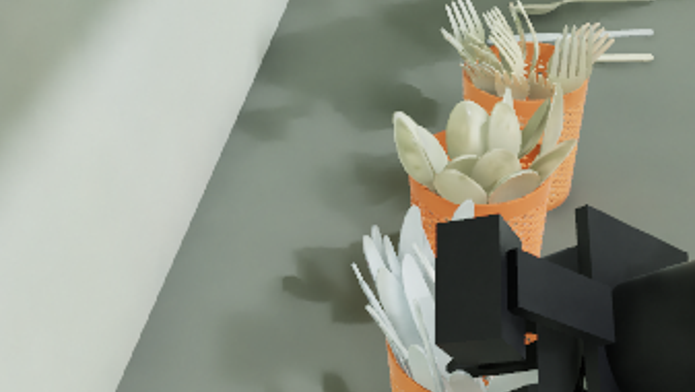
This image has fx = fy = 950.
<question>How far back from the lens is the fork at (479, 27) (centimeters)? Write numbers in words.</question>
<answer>Seventy-two centimetres.</answer>
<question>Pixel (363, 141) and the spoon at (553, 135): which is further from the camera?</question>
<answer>Pixel (363, 141).</answer>
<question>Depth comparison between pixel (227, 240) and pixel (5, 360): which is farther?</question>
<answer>Pixel (227, 240).</answer>
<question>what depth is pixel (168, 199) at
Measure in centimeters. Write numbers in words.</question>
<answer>Seventy-one centimetres.</answer>
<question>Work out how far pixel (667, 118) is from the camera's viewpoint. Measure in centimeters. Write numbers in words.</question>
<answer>Eighty-five centimetres.</answer>
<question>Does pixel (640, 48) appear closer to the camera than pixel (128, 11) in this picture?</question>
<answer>No.</answer>
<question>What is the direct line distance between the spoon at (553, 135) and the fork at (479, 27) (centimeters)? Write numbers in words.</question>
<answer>Fifteen centimetres.</answer>
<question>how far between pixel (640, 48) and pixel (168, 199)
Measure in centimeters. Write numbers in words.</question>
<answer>Fifty-two centimetres.</answer>
